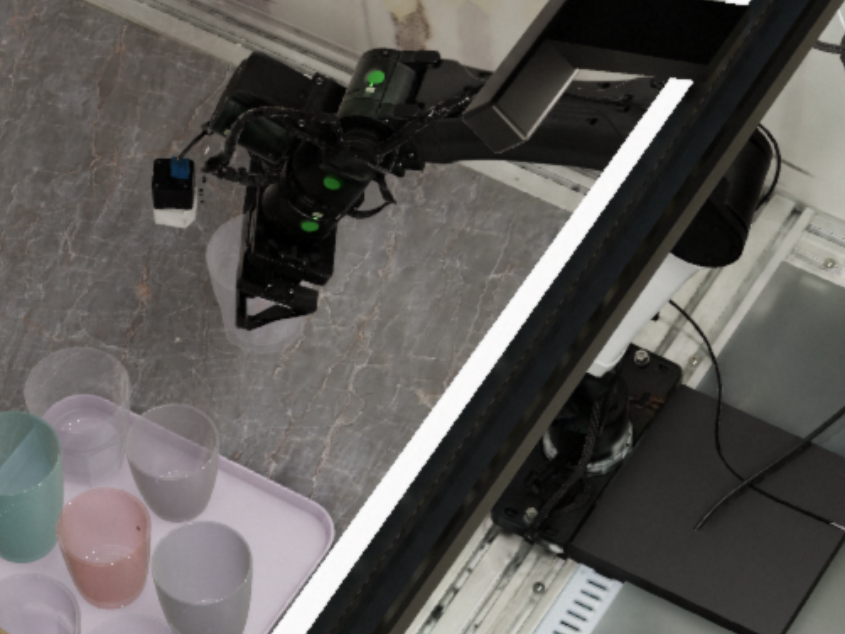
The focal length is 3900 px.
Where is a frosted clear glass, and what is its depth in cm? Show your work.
Location: (208, 558)
Endpoints: (155, 590), (250, 590)
Size in pixels = 250 - 155 = 95 px
Actual size ≈ 7.3 cm
Depth = focal length · actual size / size in pixels = 3900 · 7.3 / 95 = 299.7 cm
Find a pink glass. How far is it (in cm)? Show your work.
Location: (107, 572)
Endpoints: (103, 487), (103, 608)
Size in pixels = 608 - 487 = 121 px
Actual size ≈ 9.7 cm
Depth = focal length · actual size / size in pixels = 3900 · 9.7 / 121 = 312.6 cm
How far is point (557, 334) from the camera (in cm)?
205.0
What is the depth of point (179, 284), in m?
3.26
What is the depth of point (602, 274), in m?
2.07
